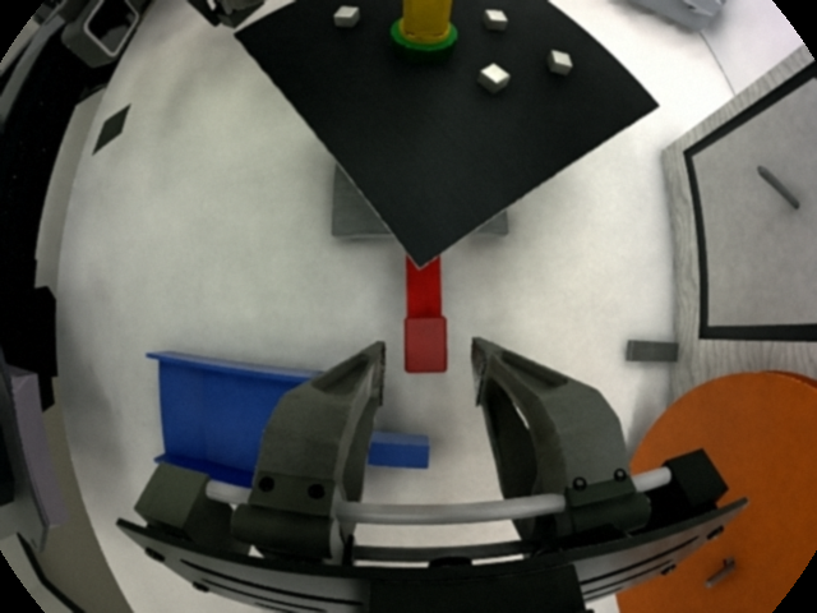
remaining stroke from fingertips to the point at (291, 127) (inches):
4.6
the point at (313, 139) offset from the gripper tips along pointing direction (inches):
4.3
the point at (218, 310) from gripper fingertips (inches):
5.7
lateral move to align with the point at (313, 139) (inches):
3.0 left
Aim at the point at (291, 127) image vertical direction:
up
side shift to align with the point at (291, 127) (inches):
3.7 left
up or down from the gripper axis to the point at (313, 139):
up
